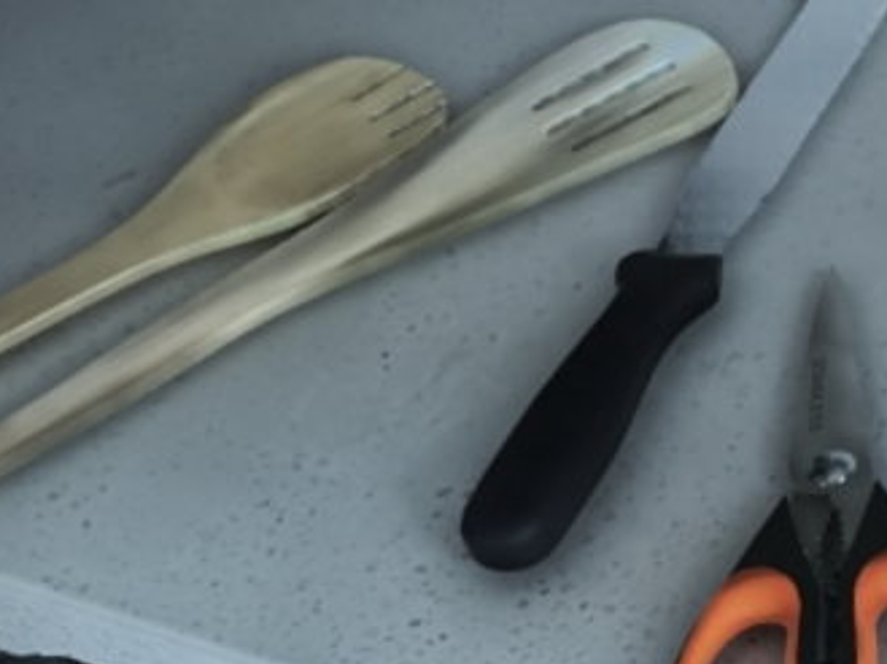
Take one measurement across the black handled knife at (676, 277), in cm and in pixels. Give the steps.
True span ≈ 3.0 cm
Edge pixels: (636, 251), (717, 303)
Apparent span = √((717 − 636)² + (303 − 251)²) = 96 px
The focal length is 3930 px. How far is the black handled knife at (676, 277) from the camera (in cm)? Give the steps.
Depth = focal length × true span ÷ apparent span = 3930 × 3.0 ÷ 96 = 122.8 cm
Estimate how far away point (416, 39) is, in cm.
130.5
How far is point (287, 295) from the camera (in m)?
1.218
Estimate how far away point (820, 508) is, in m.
1.105
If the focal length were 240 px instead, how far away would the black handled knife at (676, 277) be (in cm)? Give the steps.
Depth = focal length × true span ÷ apparent span = 240 × 3.0 ÷ 96 = 7.5 cm
